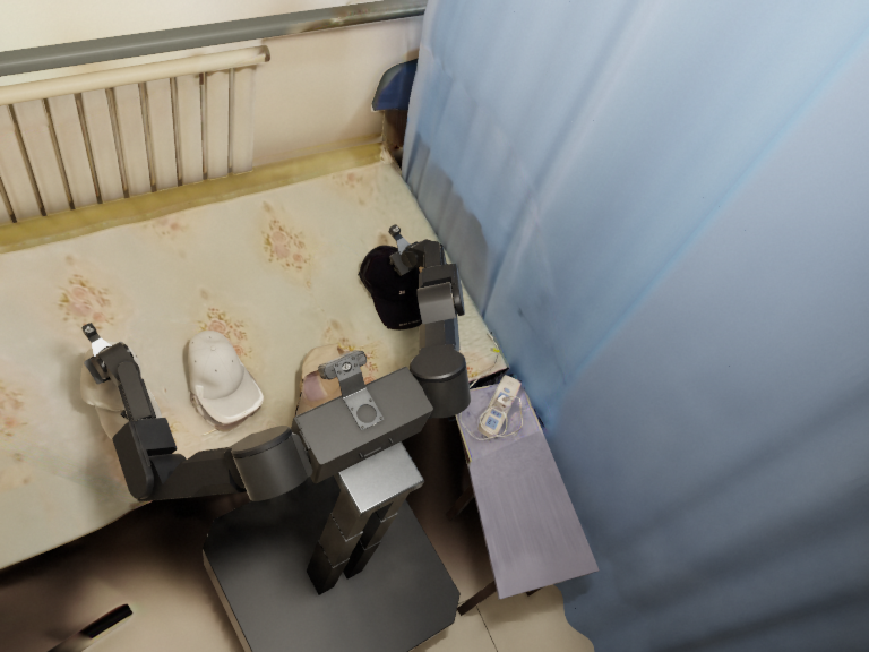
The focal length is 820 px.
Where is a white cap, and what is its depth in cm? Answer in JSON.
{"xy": [207, 370], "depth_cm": 221.2}
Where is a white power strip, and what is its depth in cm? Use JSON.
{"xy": [512, 386], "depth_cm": 251.9}
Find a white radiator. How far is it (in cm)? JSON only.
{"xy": [243, 69], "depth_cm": 232.5}
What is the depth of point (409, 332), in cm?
254.7
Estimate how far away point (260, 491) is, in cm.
154.2
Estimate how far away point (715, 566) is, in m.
2.041
